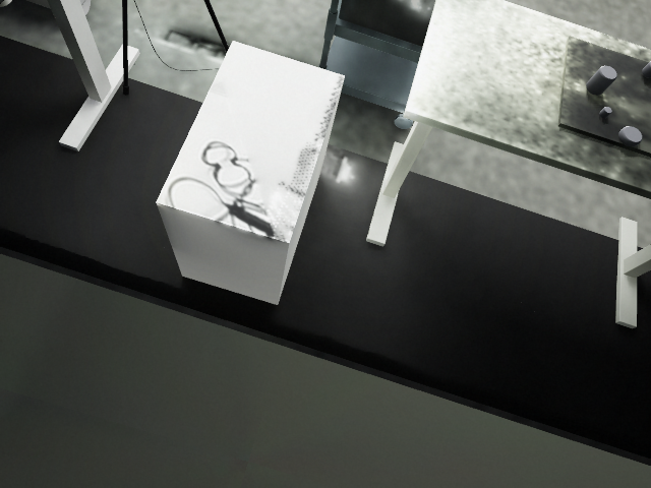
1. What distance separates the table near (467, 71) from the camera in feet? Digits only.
4.4
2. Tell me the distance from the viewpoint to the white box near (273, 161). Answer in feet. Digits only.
4.5
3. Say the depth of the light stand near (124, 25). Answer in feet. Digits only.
5.9
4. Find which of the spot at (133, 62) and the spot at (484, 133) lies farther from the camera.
spot at (133, 62)
